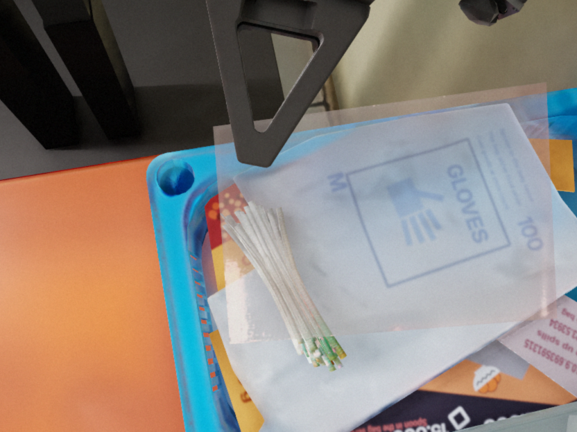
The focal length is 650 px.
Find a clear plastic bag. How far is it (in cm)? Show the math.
Position in the image: (350, 194)
Edge pixels: (220, 226), (551, 200)
Apparent span = sqrt((551 - 220)**2 + (226 - 200)**2) = 332 px
True span ~ 14.9 cm
Depth = focal length * true span / apparent span = 650 * 14.9 / 332 = 29.2 cm
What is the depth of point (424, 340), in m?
0.36
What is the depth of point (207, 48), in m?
1.04
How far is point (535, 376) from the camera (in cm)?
37.9
